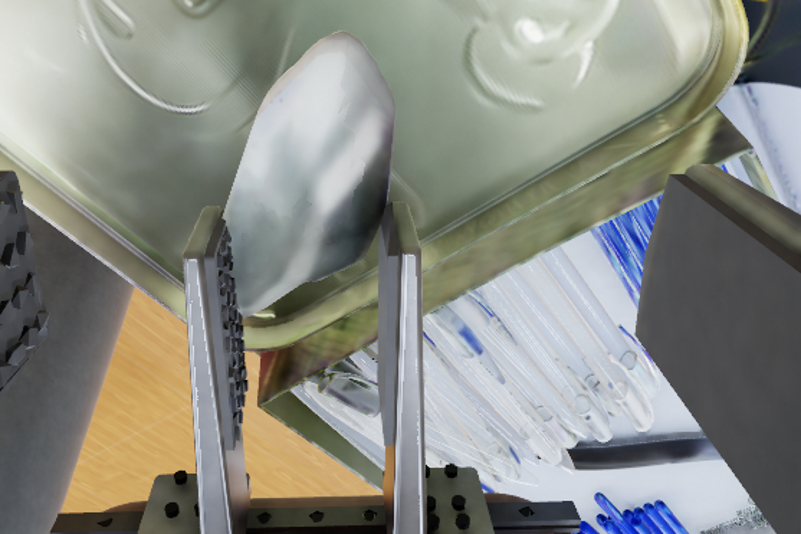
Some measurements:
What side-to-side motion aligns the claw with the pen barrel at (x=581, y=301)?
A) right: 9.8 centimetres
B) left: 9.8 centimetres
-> A
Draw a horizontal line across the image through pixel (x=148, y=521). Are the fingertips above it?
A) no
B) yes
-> B
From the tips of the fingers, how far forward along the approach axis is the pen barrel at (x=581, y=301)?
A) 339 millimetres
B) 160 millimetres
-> B
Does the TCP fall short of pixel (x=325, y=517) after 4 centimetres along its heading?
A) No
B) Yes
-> B
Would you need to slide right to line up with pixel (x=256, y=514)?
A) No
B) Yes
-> A
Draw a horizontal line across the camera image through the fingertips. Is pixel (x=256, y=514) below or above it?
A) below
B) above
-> A
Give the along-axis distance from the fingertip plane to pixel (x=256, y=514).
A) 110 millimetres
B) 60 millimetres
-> B
